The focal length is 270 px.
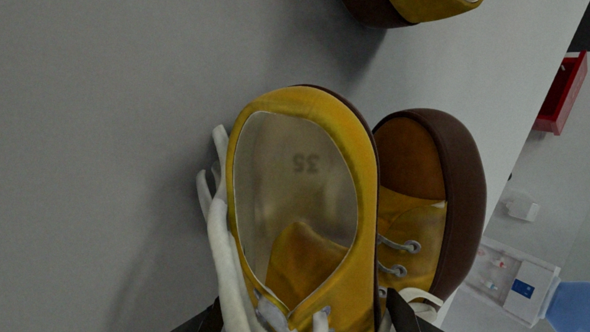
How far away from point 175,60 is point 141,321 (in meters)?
0.130

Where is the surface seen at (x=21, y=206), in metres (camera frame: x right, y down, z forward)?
(-0.100, 0.015, 0.102)

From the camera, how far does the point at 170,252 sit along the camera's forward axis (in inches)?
5.54

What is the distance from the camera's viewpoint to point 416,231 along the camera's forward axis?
0.463 ft

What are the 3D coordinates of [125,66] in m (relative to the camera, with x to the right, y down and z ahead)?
(-0.067, -0.039, 0.109)

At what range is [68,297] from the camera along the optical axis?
119mm

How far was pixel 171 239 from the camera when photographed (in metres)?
0.139

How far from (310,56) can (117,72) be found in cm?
9.7

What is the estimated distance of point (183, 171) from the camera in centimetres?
13.3

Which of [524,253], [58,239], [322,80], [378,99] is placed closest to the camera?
[58,239]

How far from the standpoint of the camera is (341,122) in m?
0.088

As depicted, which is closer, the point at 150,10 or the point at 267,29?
the point at 150,10

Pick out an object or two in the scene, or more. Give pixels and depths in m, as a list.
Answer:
- water cooler [502,281]: 1.264 m

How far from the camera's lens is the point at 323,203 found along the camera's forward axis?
139mm

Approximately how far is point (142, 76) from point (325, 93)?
2.96 inches

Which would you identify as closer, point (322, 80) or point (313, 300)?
point (313, 300)

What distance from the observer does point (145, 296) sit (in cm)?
13.9

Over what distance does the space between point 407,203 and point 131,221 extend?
0.439 feet
